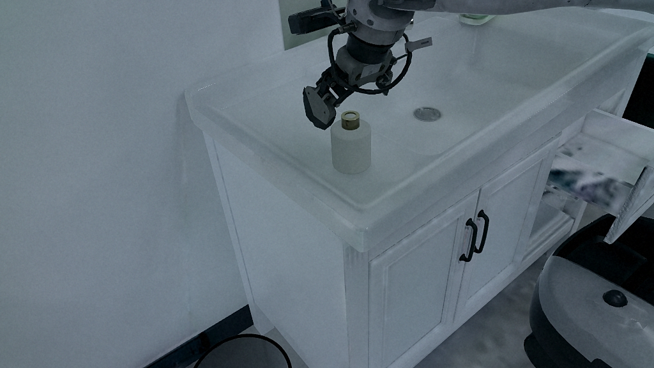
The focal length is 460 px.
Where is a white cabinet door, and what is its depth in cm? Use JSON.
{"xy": [524, 179], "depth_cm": 102.8}
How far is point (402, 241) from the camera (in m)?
0.793
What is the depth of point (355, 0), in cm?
51.8
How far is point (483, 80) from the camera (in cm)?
125.9
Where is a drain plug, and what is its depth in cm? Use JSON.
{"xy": [431, 114], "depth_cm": 112.9}
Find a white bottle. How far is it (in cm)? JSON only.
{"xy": [352, 157], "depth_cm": 73.1}
